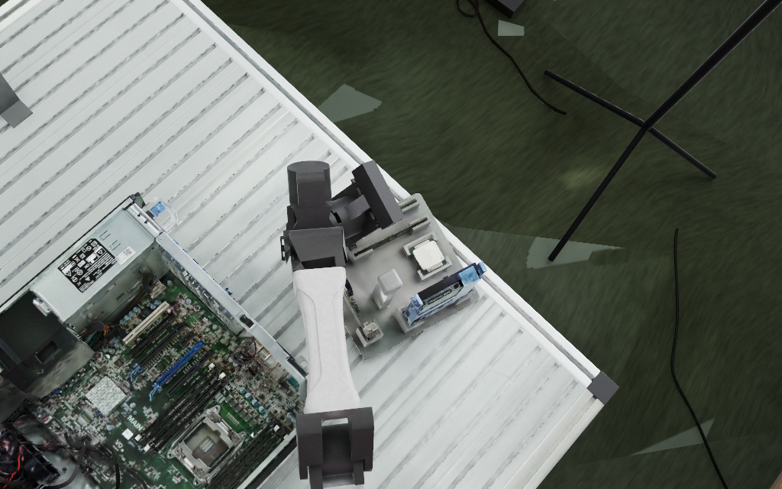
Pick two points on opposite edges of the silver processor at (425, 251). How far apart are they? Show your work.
Real span ~ 5.2 cm
Opposite edges: (420, 242), (435, 269)
Span in the image = sqrt((435 - 420)**2 + (269 - 242)**2) = 31 px
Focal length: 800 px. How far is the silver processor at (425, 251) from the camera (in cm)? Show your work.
Depth = focal length * real span / span in the image = 800 * 5.2 / 31 = 134.2 cm
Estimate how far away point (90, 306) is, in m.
1.109
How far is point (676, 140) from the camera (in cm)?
240.3
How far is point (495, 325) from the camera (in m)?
1.333
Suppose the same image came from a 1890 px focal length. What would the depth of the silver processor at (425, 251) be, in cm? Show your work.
Depth = focal length * real span / span in the image = 1890 * 5.2 / 31 = 317.0 cm
